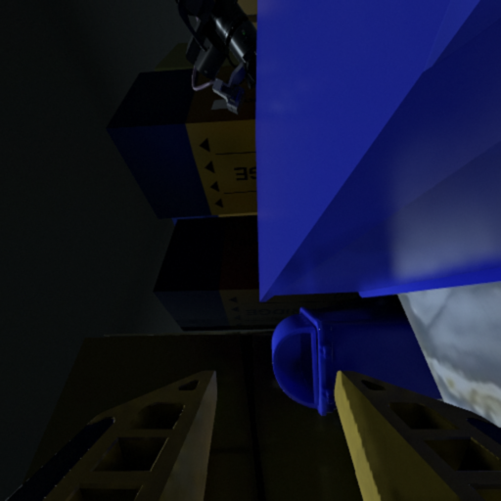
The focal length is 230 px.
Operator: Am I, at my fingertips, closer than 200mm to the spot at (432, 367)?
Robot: no
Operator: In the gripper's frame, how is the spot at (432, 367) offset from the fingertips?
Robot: It's 223mm to the right, 157mm down and 162mm forward.
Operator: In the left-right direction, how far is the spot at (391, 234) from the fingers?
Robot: From here, 40mm to the right.
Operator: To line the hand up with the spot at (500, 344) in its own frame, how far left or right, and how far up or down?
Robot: The in-plane displacement from the gripper axis to the spot at (500, 344) amounts to 219mm to the right and 72mm down.
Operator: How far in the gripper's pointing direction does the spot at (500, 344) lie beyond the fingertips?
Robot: 104mm or so.
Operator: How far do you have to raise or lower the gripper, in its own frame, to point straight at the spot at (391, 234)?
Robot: In the gripper frame, the vertical correction needed to align with the spot at (391, 234) is 55mm up.
